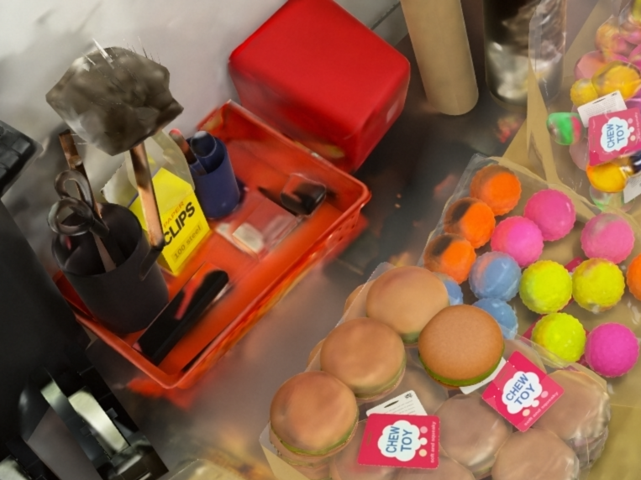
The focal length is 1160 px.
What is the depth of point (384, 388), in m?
1.18
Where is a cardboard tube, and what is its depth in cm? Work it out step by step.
Pixel: (447, 37)
Endpoints: (416, 60), (469, 47)
Size in the image = √((469 - 416)² + (60 - 47)²) = 55 px
Physical size ≈ 6.9 cm
Distance = focal length · physical size / size in the image = 1160 · 6.9 / 55 = 145.5 cm
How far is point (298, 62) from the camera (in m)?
1.42
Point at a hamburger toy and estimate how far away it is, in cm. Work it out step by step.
Pixel: (312, 425)
Endpoints: (283, 383), (345, 445)
Size in the image = √((345 - 283)² + (445 - 383)²) = 88 px
Physical size ≈ 8.9 cm
Distance = focal length · physical size / size in the image = 1160 · 8.9 / 88 = 117.3 cm
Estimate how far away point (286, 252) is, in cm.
141.5
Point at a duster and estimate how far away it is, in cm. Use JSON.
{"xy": [120, 108], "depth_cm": 111.6}
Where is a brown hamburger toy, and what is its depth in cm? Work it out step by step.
Pixel: (475, 346)
Endpoints: (430, 377), (491, 316)
Size in the image = √((491 - 430)² + (377 - 316)²) = 86 px
Physical size ≈ 9.0 cm
Distance = focal length · physical size / size in the image = 1160 · 9.0 / 86 = 121.4 cm
